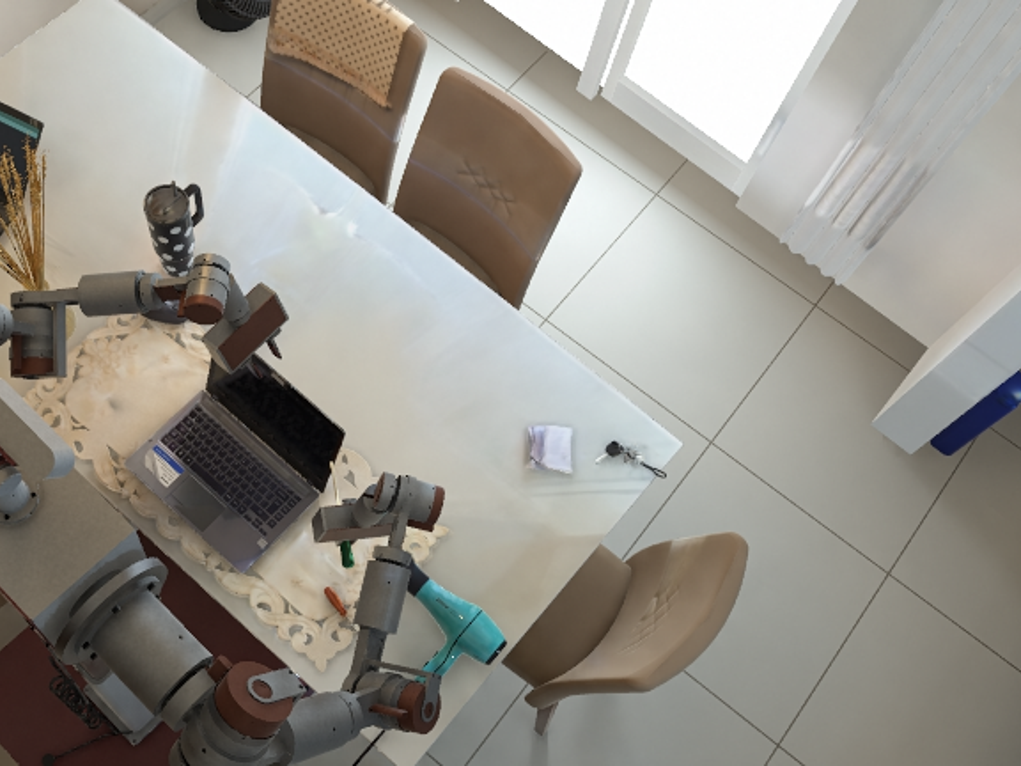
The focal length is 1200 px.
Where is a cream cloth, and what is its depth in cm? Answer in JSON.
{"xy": [155, 371], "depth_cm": 255.9}
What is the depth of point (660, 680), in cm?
222.0
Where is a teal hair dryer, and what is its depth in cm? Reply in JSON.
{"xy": [465, 625], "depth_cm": 230.2}
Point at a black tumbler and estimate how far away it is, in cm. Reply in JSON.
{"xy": [181, 238], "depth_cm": 250.4}
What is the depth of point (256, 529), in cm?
242.0
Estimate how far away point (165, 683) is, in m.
1.487
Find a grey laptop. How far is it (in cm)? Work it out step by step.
Position in the image: (202, 465)
Edges: (183, 406), (304, 512)
Size in pixels = sqrt((304 - 183)^2 + (512 - 406)^2) = 161 px
True size: about 34.6 cm
Distance from the camera = focal length * true size / size in pixels = 1200 * 34.6 / 161 = 257.9 cm
